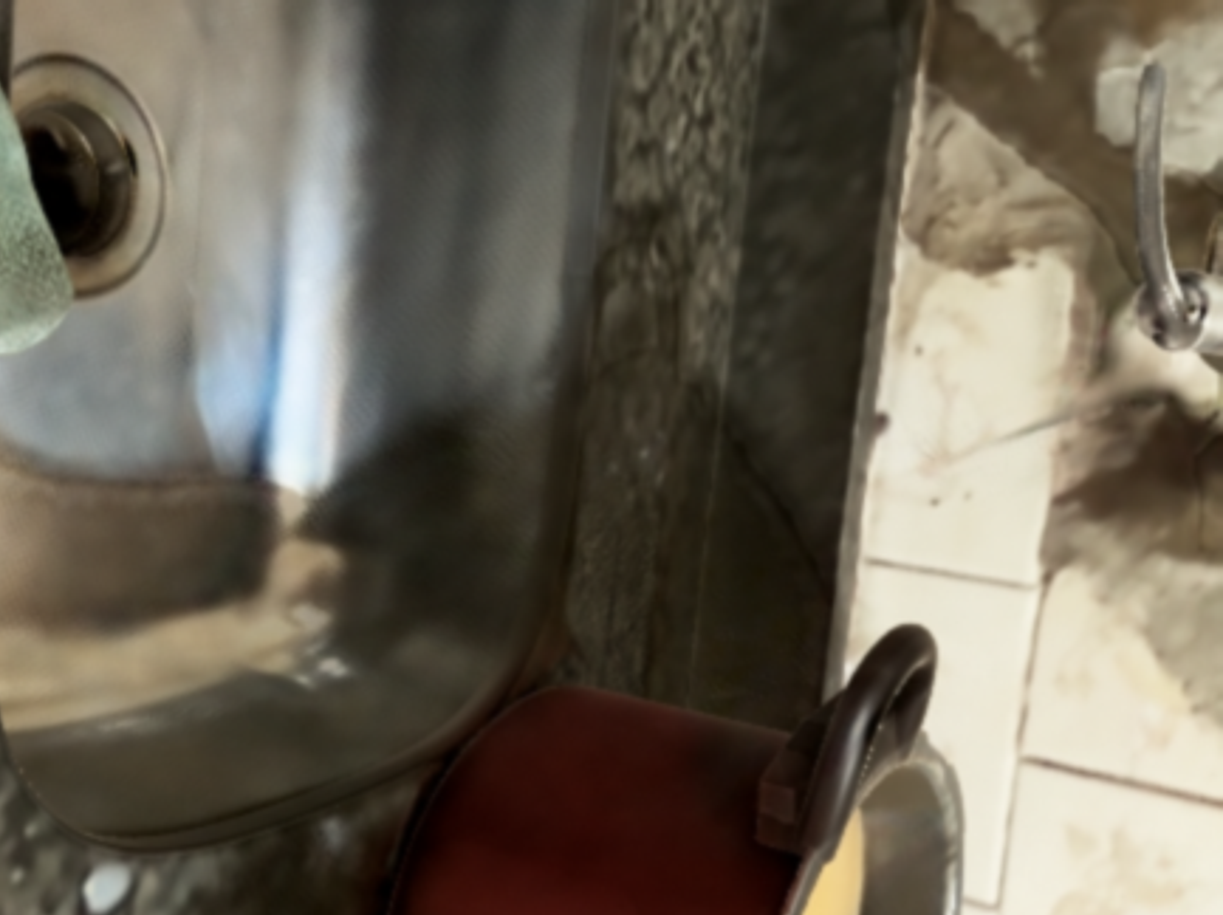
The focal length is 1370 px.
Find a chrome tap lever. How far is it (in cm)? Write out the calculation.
Location: (1165, 286)
Edges: (1139, 82), (1180, 352)
Apparent size = sqrt((1180 - 1139)^2 + (352 - 82)^2) = 273 px
Real size ≈ 9.9 cm
Depth = focal length * real size / apparent size = 1370 * 9.9 / 273 = 49.7 cm
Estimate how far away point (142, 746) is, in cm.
53.7
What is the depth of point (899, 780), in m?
0.578
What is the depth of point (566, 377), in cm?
61.3
